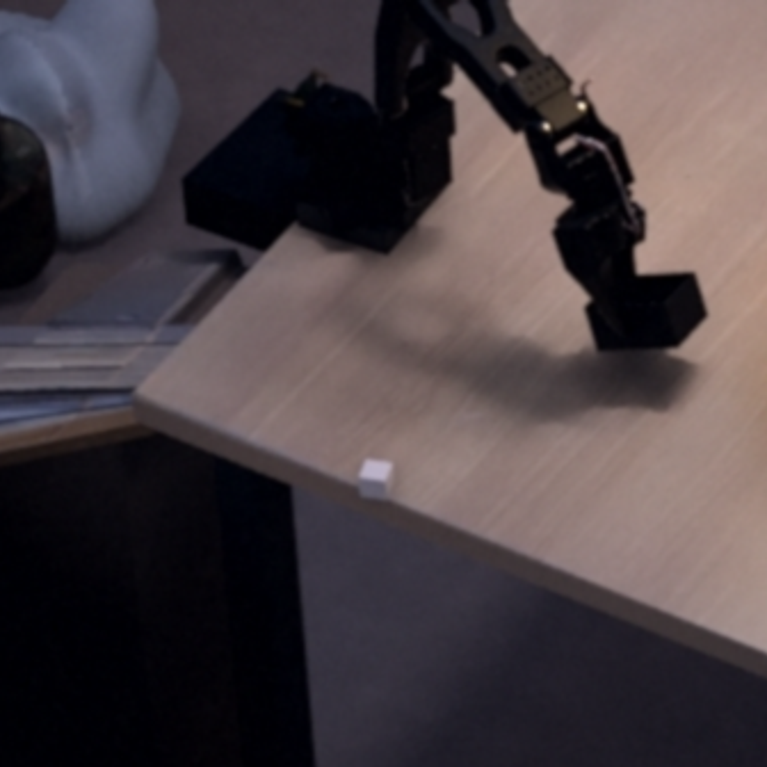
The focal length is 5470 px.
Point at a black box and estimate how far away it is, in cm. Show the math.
Position in the image: (665, 309)
Edge pixels: (584, 314), (707, 308)
Size in pixels = sqrt((707 - 584)^2 + (314 - 308)^2) = 123 px
Physical size ≈ 8.9 cm
Distance from the camera = focal length * physical size / size in pixels = 5470 * 8.9 / 123 = 395.8 cm
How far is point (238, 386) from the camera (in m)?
3.983
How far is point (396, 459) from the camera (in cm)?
391.9
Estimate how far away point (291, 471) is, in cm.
393.0
